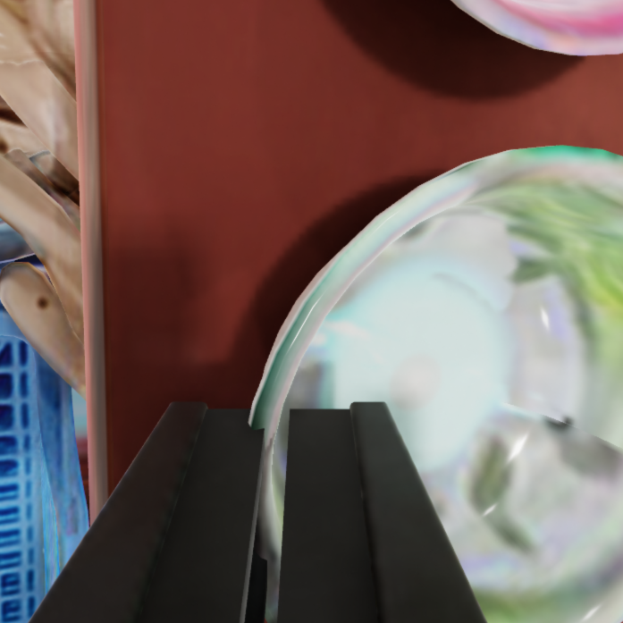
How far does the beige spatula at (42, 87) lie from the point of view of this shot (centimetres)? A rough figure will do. 39 centimetres or so.
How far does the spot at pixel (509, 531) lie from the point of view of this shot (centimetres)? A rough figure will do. 13 centimetres or so.
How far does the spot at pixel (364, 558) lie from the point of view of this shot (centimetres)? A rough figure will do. 6 centimetres or so.
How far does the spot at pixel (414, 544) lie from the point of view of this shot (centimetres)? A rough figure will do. 6 centimetres or so.
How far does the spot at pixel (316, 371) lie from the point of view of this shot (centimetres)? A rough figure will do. 12 centimetres or so.
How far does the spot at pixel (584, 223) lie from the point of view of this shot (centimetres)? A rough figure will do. 11 centimetres or so.
